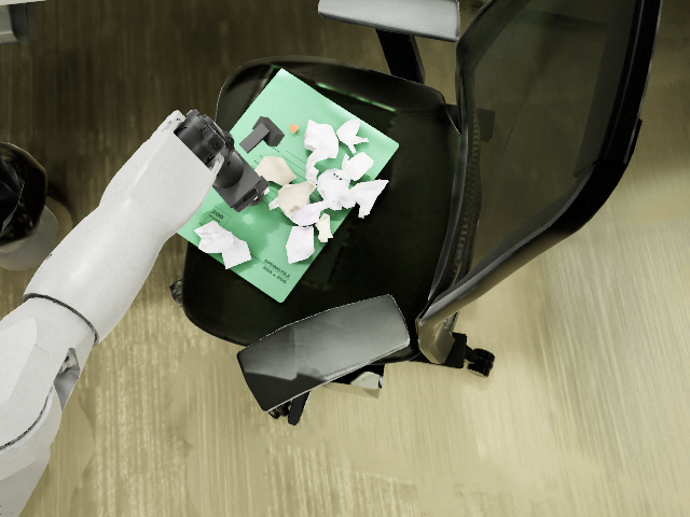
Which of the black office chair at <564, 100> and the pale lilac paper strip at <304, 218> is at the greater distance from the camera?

pale lilac paper strip

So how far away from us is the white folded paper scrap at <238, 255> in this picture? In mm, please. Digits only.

1146

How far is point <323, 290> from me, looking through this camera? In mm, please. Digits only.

1148

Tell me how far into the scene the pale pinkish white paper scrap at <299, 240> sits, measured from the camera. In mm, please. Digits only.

1152

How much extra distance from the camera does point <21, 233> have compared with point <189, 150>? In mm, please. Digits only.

544

